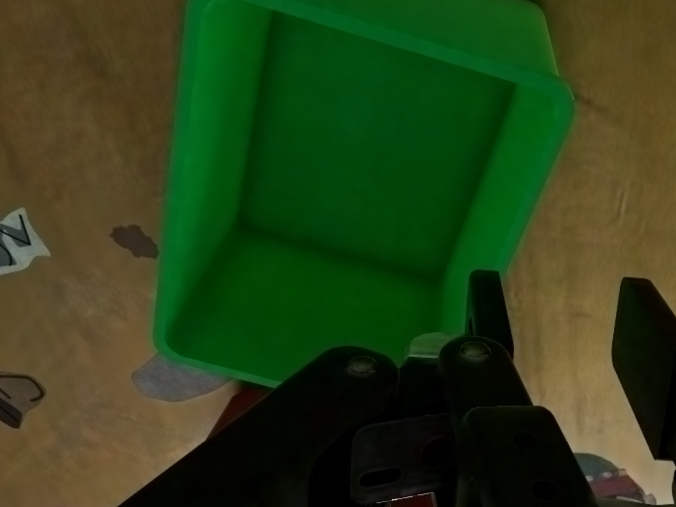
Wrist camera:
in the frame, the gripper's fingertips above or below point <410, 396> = above
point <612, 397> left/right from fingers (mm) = 57 right
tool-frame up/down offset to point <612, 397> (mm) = 122 down
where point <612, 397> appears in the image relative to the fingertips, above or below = below
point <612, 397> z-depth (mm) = 348
